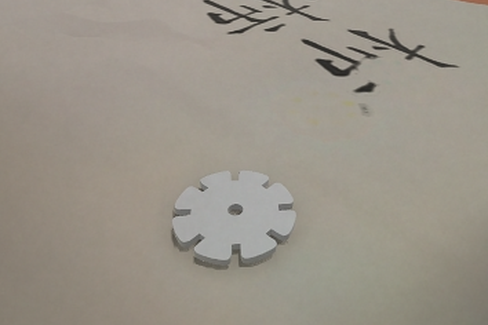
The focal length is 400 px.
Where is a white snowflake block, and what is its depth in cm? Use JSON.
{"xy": [251, 193], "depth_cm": 11.6}
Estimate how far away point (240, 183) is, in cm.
11.9
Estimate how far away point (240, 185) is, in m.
0.118
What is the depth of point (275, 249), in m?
0.102
